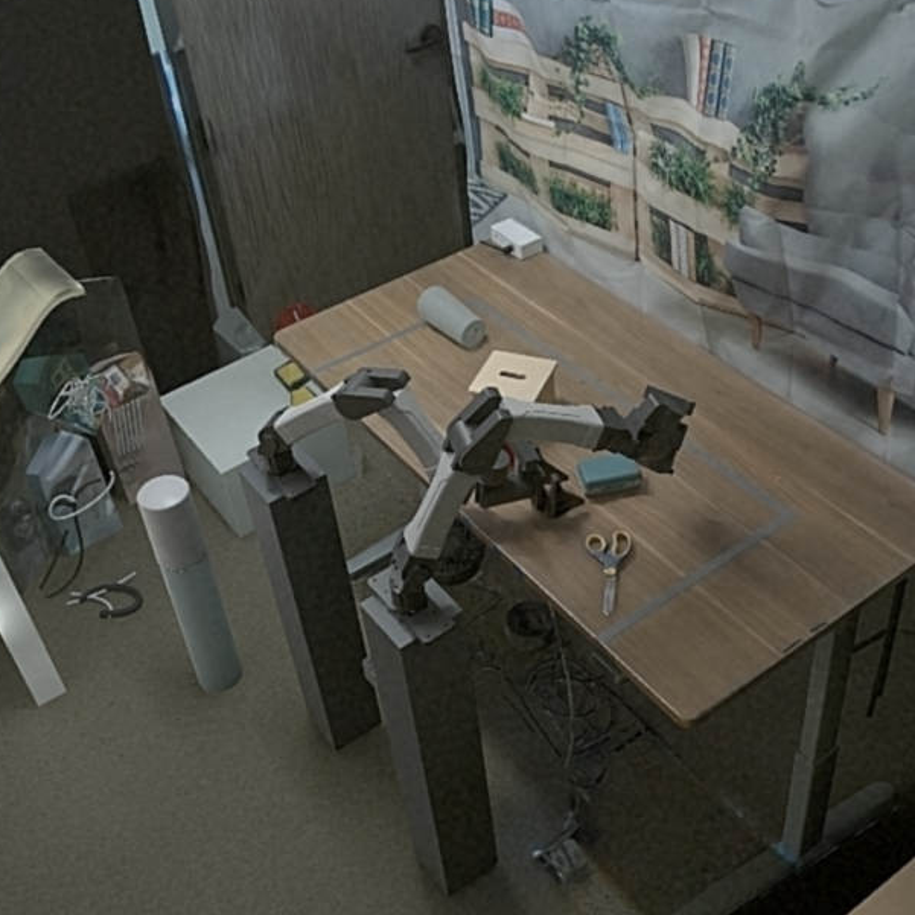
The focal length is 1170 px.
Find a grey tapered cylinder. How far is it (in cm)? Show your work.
Position in the image: (463, 323)
Endpoints: (422, 293), (479, 341)
Span in pixels = sqrt((479 - 422)^2 + (341 - 293)^2) = 75 px
True span ≈ 18.7 cm
Depth = focal length * true span / span in pixels = 1170 * 18.7 / 75 = 291.7 cm
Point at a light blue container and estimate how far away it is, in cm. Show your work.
Position in the image: (596, 480)
Endpoints: (579, 481), (639, 469)
Span in pixels = sqrt((639 - 579)^2 + (481 - 469)^2) = 61 px
True span ≈ 12.0 cm
Depth = focal length * true span / span in pixels = 1170 * 12.0 / 61 = 230.2 cm
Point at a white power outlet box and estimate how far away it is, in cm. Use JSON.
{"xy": [503, 235], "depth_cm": 307.1}
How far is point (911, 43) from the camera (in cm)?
186.2
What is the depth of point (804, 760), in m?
2.383
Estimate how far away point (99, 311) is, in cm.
357.1
